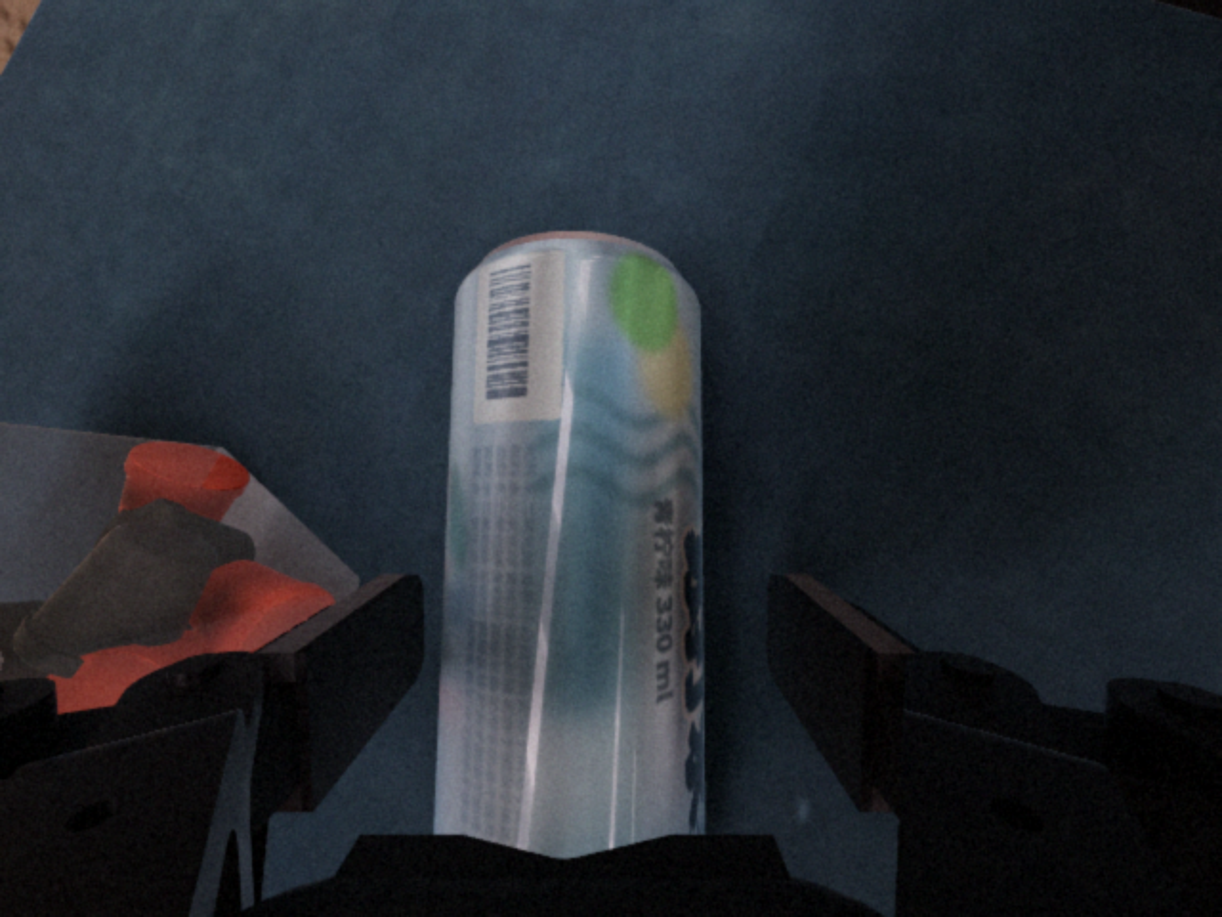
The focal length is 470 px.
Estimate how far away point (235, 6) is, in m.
0.19
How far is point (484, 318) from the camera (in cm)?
8.9
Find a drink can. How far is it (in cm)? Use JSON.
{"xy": [560, 522], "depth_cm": 8.0}
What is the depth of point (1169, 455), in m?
0.11
